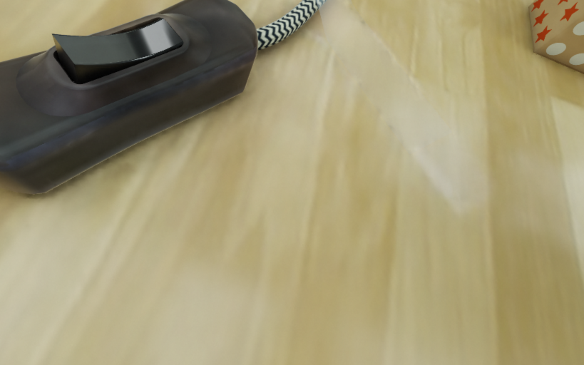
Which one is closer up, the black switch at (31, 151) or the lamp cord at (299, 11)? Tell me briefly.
The black switch, by the look of it.

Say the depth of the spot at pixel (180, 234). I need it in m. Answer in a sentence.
Its depth is about 0.066 m.

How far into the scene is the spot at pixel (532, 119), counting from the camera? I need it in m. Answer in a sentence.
The depth is 0.107 m.

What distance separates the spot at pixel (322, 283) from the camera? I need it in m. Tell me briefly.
Close to 0.070 m.

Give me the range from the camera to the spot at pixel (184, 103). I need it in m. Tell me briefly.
0.067 m or so.

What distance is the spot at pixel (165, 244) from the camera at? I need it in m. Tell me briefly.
0.065 m.

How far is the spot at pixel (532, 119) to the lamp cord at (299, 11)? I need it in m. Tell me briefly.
About 0.085 m apart.

